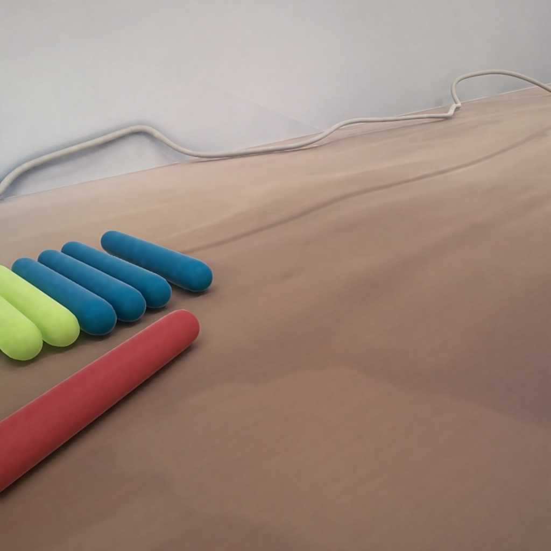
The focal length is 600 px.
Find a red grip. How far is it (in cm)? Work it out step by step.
Position in the image: (46, 428)
Edge pixels: (74, 373), (103, 412)
Apparent size = √((103 − 74)² + (412 − 373)²) = 49 px
True size ≈ 1.3 cm
Distance from the camera = focal length × true size ÷ apparent size = 600 × 1.3 ÷ 49 = 15.9 cm
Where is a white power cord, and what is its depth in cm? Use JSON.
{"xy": [535, 81], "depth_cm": 89.7}
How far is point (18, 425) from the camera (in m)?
0.14
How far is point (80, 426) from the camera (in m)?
0.16
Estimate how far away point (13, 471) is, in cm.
14.0
